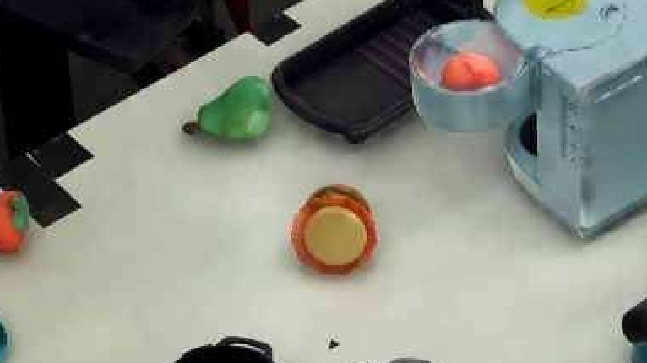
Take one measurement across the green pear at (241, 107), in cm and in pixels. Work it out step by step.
Physical size ≈ 7.6 cm
Edge pixels: (201, 107), (270, 107)
Size in pixels = 270 − 201 = 69 px
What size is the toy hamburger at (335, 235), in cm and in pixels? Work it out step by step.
Physical size ≈ 8.6 cm
Edge pixels: (314, 192), (352, 269)
Size in pixels = √((352 − 314)² + (269 − 192)²) = 86 px
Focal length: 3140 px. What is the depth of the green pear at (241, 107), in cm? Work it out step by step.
Depth = focal length × physical size / size in pixels = 3140 × 7.6 / 69 = 345.9 cm
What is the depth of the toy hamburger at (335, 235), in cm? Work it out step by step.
Depth = focal length × physical size / size in pixels = 3140 × 8.6 / 86 = 314.0 cm
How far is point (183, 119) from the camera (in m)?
3.310
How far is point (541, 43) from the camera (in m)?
3.070
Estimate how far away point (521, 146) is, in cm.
320.0
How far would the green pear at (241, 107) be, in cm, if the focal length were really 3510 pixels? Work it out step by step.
Depth = focal length × physical size / size in pixels = 3510 × 7.6 / 69 = 386.6 cm
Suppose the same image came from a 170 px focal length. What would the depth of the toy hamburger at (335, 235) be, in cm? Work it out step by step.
Depth = focal length × physical size / size in pixels = 170 × 8.6 / 86 = 17.0 cm
